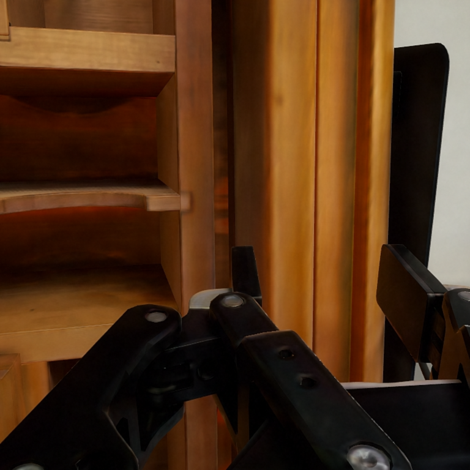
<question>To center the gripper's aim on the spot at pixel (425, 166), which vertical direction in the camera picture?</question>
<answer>up</answer>
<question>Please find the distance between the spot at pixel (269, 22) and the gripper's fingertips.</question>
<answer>10.0 centimetres</answer>
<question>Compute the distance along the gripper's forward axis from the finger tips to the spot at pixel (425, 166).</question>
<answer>6.9 centimetres</answer>
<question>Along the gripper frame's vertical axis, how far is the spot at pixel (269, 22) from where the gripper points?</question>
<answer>7.9 centimetres up</answer>
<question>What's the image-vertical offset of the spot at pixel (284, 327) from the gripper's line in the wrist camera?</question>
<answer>4.3 centimetres down</answer>
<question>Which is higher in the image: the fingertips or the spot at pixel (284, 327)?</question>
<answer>the fingertips</answer>
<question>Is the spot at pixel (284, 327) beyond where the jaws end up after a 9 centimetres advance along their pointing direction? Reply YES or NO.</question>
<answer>NO</answer>
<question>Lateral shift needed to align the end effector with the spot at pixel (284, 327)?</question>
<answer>0.3 centimetres to the left</answer>
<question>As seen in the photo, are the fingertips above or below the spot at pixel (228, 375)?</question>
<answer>above</answer>
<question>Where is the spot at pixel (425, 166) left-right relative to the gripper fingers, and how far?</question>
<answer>6.4 centimetres to the right</answer>
